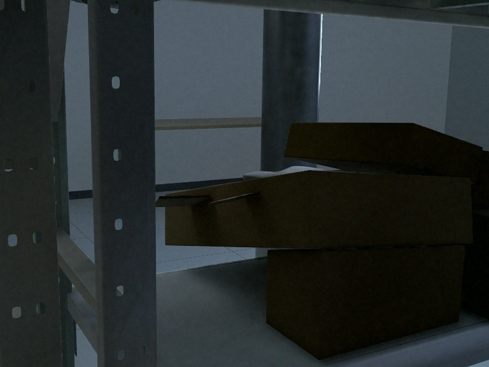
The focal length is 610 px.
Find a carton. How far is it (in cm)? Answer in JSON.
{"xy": [390, 290], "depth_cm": 73.0}
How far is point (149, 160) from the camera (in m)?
0.52
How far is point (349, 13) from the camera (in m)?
1.06
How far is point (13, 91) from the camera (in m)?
0.46
